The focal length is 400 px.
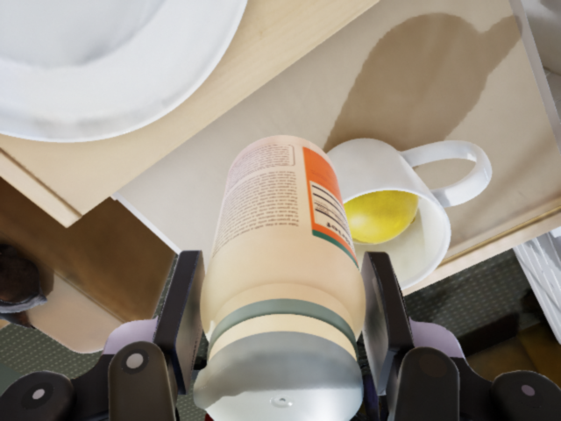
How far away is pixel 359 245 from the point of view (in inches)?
12.87

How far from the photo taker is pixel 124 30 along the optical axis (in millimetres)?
235

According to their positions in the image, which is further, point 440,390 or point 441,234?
point 441,234

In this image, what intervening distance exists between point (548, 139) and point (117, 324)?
1.498 feet

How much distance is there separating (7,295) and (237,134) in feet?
0.817

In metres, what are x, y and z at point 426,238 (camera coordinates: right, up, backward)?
(0.106, -0.020, -0.289)

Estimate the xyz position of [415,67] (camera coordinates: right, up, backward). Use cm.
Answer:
(10.0, 10.5, -29.5)

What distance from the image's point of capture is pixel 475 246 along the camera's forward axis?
38.9 cm

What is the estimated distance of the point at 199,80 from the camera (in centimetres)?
24.1

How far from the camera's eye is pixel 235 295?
103 mm

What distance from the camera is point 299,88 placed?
0.997 feet

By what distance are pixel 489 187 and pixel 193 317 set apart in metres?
0.323

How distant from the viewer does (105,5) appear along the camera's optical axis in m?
0.228

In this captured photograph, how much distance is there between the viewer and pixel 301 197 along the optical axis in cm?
12.7

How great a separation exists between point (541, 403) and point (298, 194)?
0.262 feet

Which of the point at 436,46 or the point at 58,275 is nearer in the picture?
the point at 436,46

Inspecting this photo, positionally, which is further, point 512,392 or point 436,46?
point 436,46
